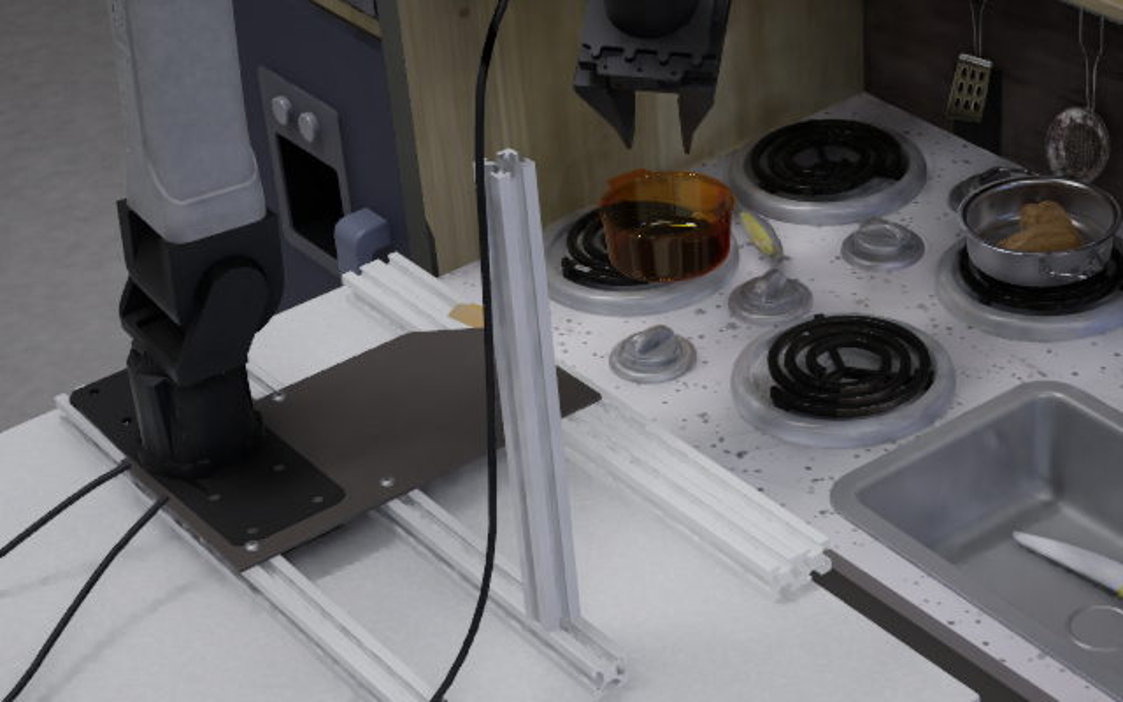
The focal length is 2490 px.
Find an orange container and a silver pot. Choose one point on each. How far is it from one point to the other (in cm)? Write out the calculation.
Orange container: pixel (667, 241), depth ≈ 155.1 cm
Silver pot: pixel (1102, 213), depth ≈ 156.6 cm
Offset in the image plane ≈ 27.4 cm
Depth offset = 156.6 - 155.1 = 1.5 cm
Distance = √(offset in the image plane² + depth offset²) = √(27.4² + 1.5²) = 27.4 cm
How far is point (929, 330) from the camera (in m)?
1.537
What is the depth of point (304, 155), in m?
1.775
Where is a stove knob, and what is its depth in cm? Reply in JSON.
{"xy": [778, 293], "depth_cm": 156.7}
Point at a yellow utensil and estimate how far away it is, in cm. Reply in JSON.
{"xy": [762, 237], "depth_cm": 163.1}
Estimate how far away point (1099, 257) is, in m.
1.510
